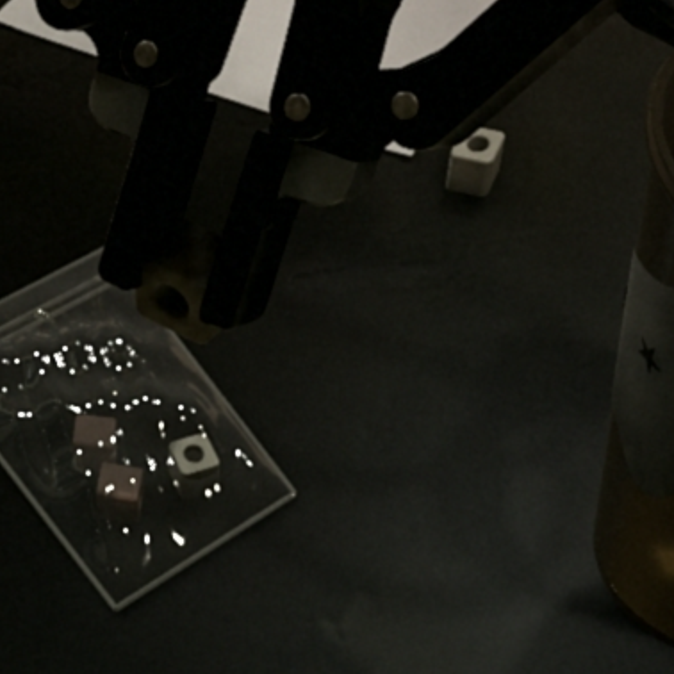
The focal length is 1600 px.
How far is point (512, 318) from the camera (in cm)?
50.5
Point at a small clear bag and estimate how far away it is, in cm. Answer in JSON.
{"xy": [177, 487], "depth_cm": 44.6}
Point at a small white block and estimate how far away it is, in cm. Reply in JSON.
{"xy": [485, 157], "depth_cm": 53.4}
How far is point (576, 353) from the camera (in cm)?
49.4
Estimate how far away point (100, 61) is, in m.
0.30
